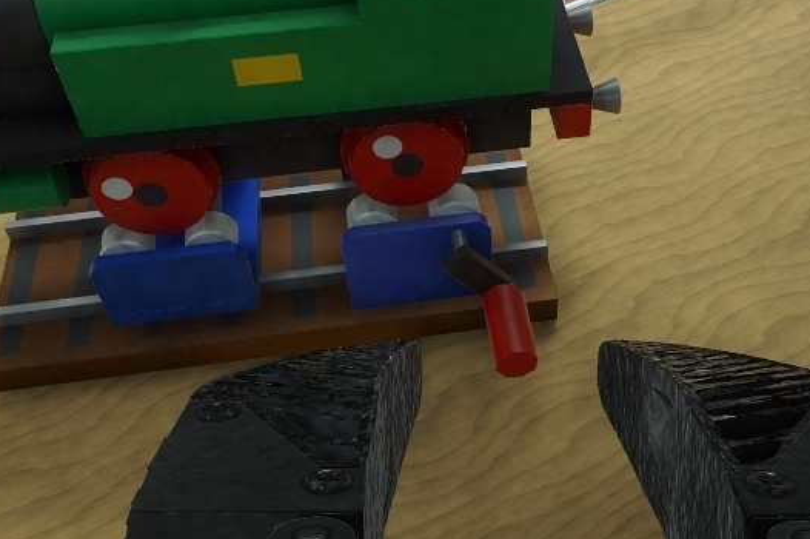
Lateral offset, tool tip to the toy train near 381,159 (mm)?
30 millimeters to the left to line up with the toy train.
Measured only along the gripper's pointing direction, how far away from the fingertips is the blue toy chassis near 170,274 (mm)?
About 74 millimeters, forward only.
The blue toy chassis near 170,274 sideways from the fingers: how far (mm)?
83 millimeters to the left, more or less.
Check whether the end effector's approach axis comes within 30 millimeters of point 287,291. Reply YES or NO.
NO
What is the forward (approach-axis) distance from the jaw tips to the toy train (mm)?
Around 74 millimeters to go.
Figure out if the end effector must move up or down in its own image frame to point at the toy train.
Up.
What's the straight-line gap from fingertip to point 493,270 (mm)?
Roughly 74 millimeters.
